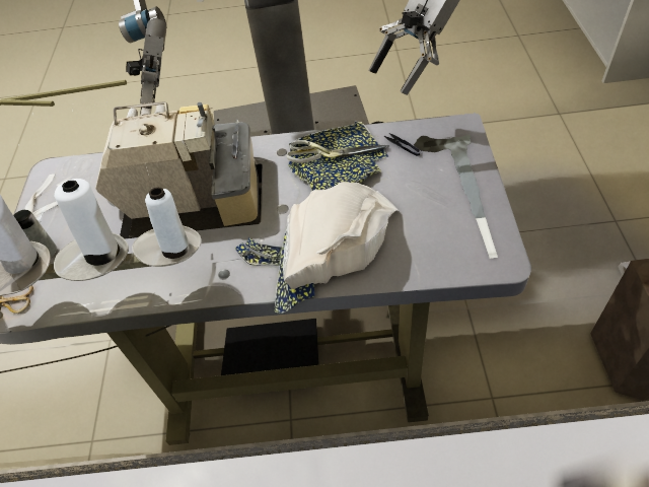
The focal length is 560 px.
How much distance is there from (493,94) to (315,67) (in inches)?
34.14

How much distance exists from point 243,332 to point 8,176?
1.433 metres

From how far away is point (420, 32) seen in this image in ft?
3.675

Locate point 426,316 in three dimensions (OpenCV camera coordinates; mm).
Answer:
(242, 172, 1338)

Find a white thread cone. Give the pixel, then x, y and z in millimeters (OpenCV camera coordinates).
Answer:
(94,245), at (-398, 3, 977)

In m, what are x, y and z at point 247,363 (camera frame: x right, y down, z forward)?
(-0.236, 0.370, 1.737)

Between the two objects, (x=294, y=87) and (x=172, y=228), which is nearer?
(x=172, y=228)

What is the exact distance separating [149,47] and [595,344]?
1539 mm

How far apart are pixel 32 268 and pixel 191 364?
2.734 ft

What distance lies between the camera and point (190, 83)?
2.803 m

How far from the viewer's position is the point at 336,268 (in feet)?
3.532

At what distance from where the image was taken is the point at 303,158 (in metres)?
1.287

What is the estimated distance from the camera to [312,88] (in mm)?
2694

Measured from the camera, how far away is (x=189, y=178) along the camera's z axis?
1173mm

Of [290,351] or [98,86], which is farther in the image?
[290,351]

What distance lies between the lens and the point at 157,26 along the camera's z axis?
135.4 cm

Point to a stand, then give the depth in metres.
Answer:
(145, 251), 1.024 metres

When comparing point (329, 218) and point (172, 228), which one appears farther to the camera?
point (329, 218)

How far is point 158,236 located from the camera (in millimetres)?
973

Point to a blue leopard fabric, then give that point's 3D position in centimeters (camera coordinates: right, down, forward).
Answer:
[282,301], at (-8.0, 11.1, 107.5)

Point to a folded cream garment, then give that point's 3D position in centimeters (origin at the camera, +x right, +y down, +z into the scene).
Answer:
(320, 236), at (-0.7, -1.2, 105.6)
